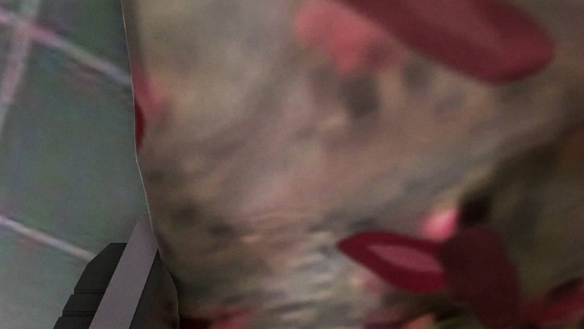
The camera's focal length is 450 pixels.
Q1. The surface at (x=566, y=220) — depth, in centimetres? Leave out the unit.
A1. 6.1

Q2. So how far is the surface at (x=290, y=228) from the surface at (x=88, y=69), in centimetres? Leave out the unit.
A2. 5.3

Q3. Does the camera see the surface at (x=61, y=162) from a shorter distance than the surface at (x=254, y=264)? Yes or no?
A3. No

